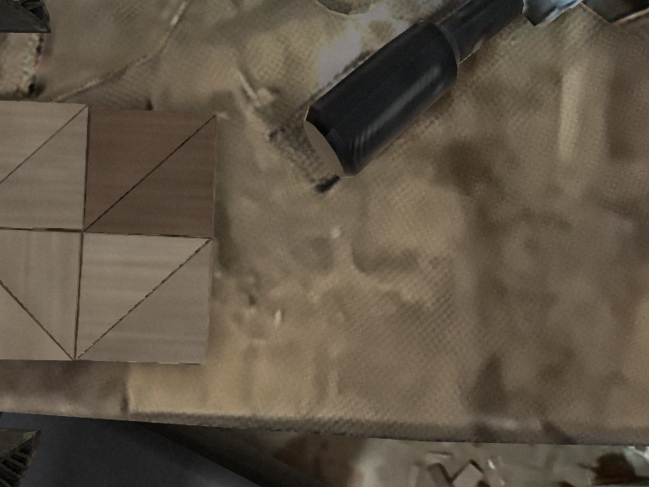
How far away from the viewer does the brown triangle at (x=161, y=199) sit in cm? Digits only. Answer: 23.8
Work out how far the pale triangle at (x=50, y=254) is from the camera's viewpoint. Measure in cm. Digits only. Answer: 23.1
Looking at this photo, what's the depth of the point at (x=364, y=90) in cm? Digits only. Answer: 21.7
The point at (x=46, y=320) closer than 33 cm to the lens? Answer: yep
